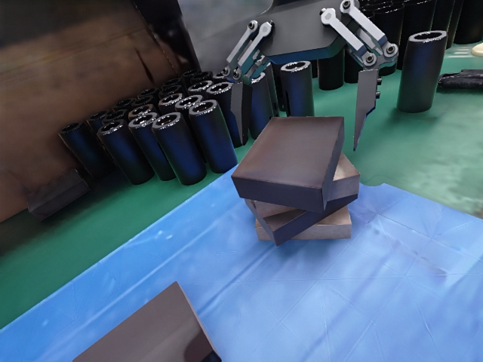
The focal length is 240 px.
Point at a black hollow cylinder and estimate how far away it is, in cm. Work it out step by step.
Position in the image: (90, 153)
Endpoints: (77, 158), (98, 141)
Size in the image = √((98 − 77)² + (158 − 141)²) = 27 px
True size ≈ 4.8 cm
Distance from the camera = focal length × true size ÷ size in the image = 240 × 4.8 ÷ 27 = 42.7 cm
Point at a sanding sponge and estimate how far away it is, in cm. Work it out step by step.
Position in the image: (310, 157)
Endpoints: (249, 149), (337, 165)
Size in the image = √((337 − 249)² + (165 − 149)²) = 89 px
True size ≈ 8.0 cm
Distance from the camera = focal length × true size ÷ size in the image = 240 × 8.0 ÷ 89 = 21.6 cm
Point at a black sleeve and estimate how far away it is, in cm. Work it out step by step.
Position in the image: (213, 134)
Endpoints: (200, 102), (227, 171)
Size in the image = √((227 − 200)² + (171 − 102)²) = 74 px
True size ≈ 11.1 cm
Distance from the camera = focal length × true size ÷ size in the image = 240 × 11.1 ÷ 74 = 36.0 cm
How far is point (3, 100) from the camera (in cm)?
40.4
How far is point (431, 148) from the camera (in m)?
0.317
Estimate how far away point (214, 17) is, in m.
0.599
